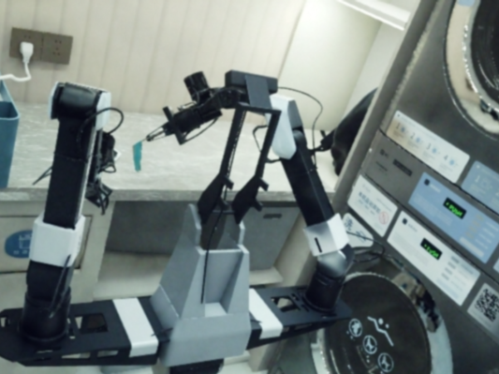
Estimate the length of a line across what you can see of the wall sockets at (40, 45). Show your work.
Actual size ≈ 17.1 cm
Opposite edges: (10, 41), (70, 50)
Size in pixels = √((70 - 10)² + (50 - 41)²) = 61 px
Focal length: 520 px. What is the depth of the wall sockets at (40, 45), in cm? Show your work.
Distance = focal length × actual size / size in pixels = 520 × 17.1 / 61 = 145.8 cm
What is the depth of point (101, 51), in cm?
164.5
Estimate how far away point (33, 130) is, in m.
1.473
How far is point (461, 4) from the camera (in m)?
1.327
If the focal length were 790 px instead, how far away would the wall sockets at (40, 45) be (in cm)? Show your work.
Distance = focal length × actual size / size in pixels = 790 × 17.1 / 61 = 221.5 cm
